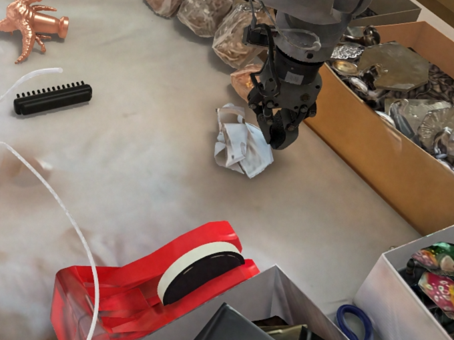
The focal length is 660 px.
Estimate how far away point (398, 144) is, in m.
0.828
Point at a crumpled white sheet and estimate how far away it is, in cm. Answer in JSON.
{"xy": [242, 148], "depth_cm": 86.3}
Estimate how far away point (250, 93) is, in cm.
84.4
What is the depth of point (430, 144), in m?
0.828
